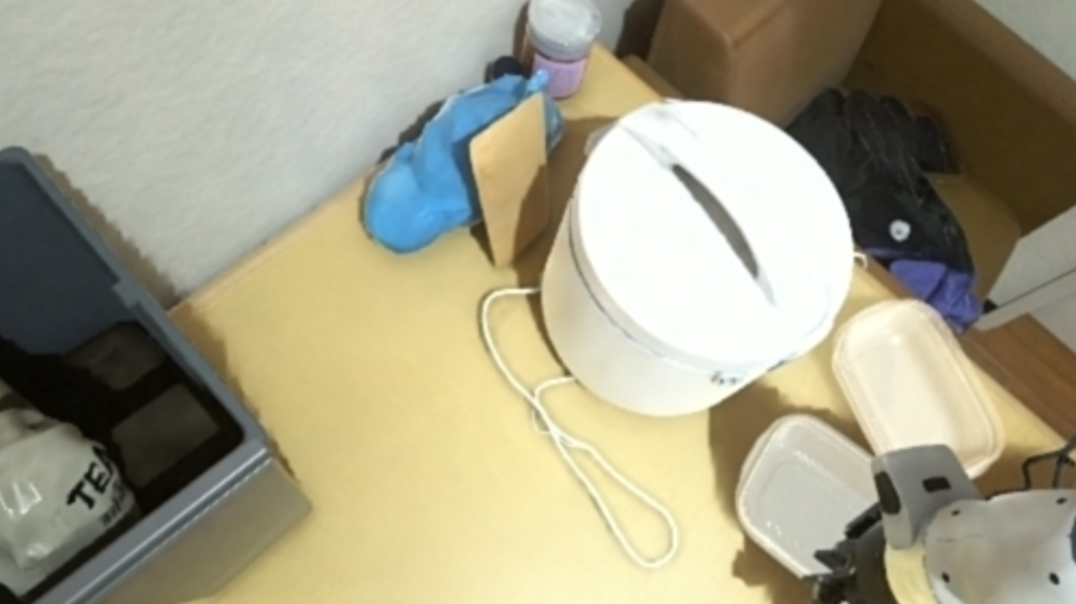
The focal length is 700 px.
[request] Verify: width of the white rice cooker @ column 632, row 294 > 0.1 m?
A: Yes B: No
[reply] A: Yes
